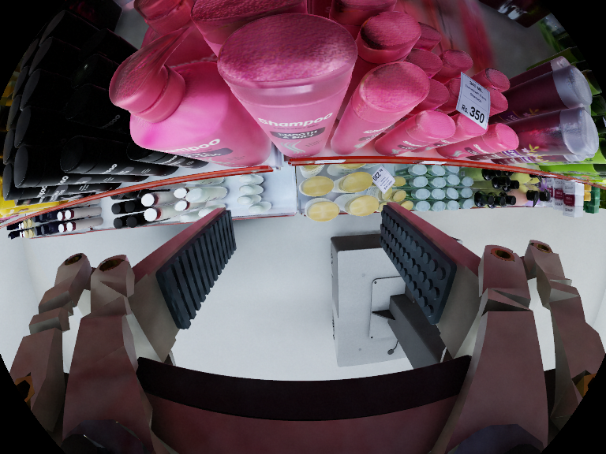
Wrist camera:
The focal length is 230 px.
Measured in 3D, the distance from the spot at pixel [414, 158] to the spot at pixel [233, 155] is 219 mm.
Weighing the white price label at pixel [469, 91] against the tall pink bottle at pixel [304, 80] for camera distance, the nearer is the tall pink bottle.
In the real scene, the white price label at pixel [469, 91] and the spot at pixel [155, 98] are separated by 248 mm, point to point.
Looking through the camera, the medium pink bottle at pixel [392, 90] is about 109 mm away.
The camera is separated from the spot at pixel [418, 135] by 168 mm.
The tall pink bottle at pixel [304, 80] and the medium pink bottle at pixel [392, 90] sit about 67 mm from each other.
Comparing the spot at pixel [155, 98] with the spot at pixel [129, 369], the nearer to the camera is the spot at pixel [129, 369].
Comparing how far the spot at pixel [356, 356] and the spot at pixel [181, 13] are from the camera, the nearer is the spot at pixel [181, 13].
